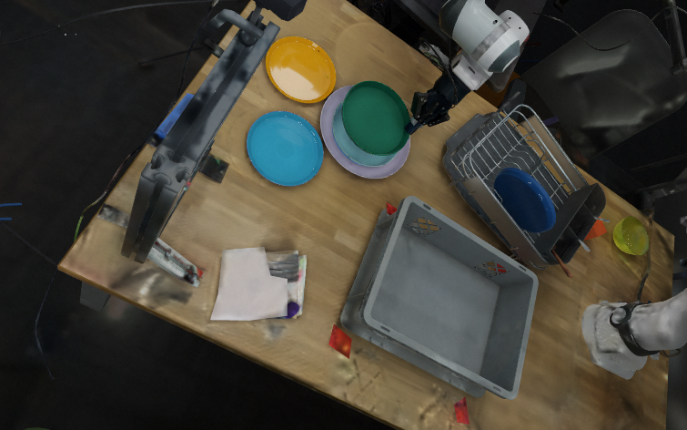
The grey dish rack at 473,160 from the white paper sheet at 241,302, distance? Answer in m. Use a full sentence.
The grey dish rack at 473,160 and the white paper sheet at 241,302 sit about 0.68 meters from each other.
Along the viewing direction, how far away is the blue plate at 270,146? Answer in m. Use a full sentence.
The range from the camera to the blue plate at 270,146 is 1.14 meters.
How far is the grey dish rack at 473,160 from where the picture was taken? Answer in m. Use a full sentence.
From the lens, the grey dish rack at 473,160 is about 1.32 meters away.
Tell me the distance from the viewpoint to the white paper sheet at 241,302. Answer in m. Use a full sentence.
The camera is separated from the white paper sheet at 241,302 by 1.02 meters.
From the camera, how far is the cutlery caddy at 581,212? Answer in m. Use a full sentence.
In this image, the depth of the cutlery caddy at 581,212 is roughly 1.33 meters.
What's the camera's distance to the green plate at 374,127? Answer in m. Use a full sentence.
From where the picture was taken, the green plate at 374,127 is about 1.19 meters away.
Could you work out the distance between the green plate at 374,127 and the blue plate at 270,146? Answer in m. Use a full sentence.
The real-world distance between the green plate at 374,127 and the blue plate at 270,146 is approximately 0.24 meters.
